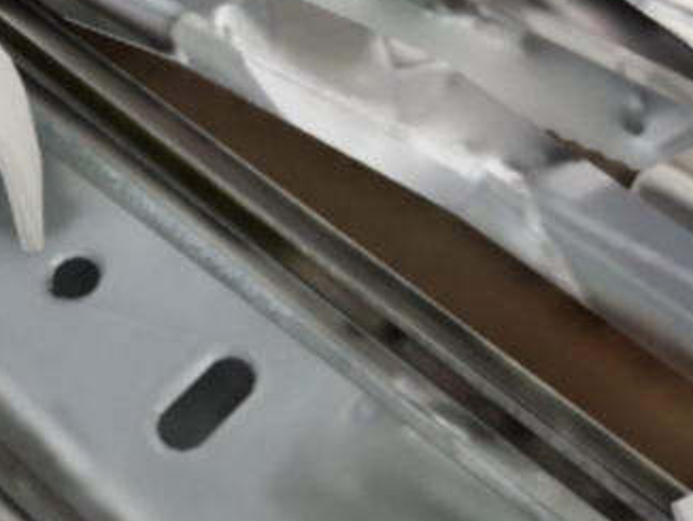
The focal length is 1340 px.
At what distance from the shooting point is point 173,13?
127 millimetres

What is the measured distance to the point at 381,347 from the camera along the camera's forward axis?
0.111 meters

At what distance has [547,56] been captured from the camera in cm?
14.8

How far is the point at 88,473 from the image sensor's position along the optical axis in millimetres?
104

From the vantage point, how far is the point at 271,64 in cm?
12.4

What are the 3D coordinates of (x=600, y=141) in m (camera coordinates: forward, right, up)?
(0.141, 0.026, 0.012)

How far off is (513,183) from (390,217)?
20mm

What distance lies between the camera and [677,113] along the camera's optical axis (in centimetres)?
14.3

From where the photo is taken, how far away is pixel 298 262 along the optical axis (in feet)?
0.392

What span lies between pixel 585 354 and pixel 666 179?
0.058ft

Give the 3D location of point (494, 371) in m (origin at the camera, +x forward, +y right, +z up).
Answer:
(0.110, 0.012, -0.009)

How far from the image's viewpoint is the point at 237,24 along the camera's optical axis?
0.414ft

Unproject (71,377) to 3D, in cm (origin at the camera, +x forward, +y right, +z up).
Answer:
(10.8, -2.2, -0.9)

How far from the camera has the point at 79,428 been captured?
106 mm
